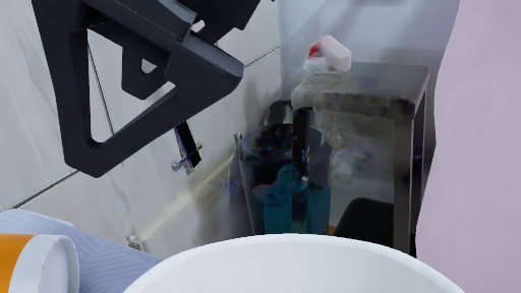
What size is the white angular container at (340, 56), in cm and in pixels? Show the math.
True span ≈ 8.4 cm
Opposite edges: (308, 53), (351, 53)
Span in the image = 351 − 308 = 43 px
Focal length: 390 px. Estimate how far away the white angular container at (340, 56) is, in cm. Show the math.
Distance from the camera = focal length × true span ÷ span in the image = 390 × 8.4 ÷ 43 = 76.2 cm
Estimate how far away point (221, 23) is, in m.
0.219
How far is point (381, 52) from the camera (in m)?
1.128
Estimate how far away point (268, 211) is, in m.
1.031
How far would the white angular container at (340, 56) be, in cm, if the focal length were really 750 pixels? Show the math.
Distance from the camera = focal length × true span ÷ span in the image = 750 × 8.4 ÷ 43 = 146.5 cm
